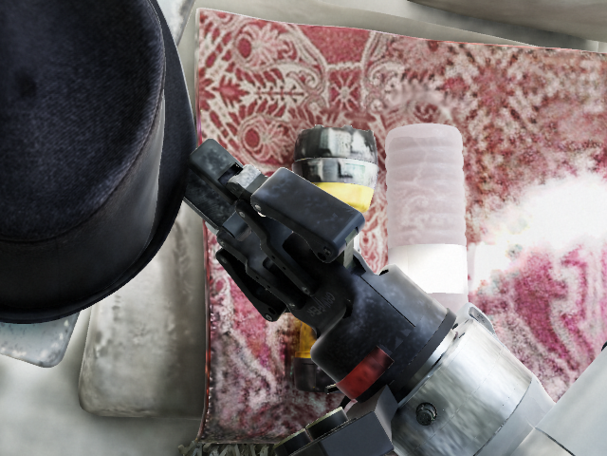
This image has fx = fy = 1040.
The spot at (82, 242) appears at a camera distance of 53 cm.
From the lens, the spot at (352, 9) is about 86 cm away.
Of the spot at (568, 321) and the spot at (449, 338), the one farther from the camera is the spot at (568, 321).
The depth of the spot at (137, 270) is 59 cm.
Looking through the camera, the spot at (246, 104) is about 82 cm away.
